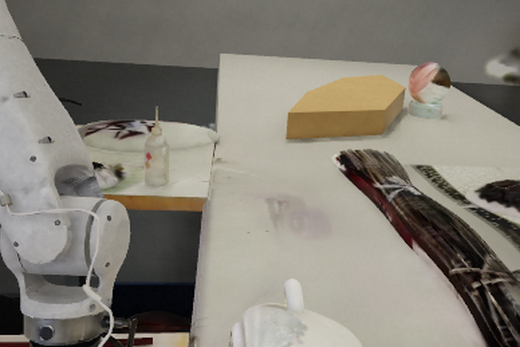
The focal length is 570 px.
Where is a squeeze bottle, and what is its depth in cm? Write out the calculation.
Position in the image: (157, 153)
Edges: (156, 107), (156, 186)
Size in the image = 186 - 107 = 79 px
True size ≈ 19.5 cm
Distance from the camera = focal length × true size / size in the image = 570 × 19.5 / 79 = 140.7 cm
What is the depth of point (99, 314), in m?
0.546
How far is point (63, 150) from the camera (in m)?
0.537
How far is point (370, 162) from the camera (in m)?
1.625
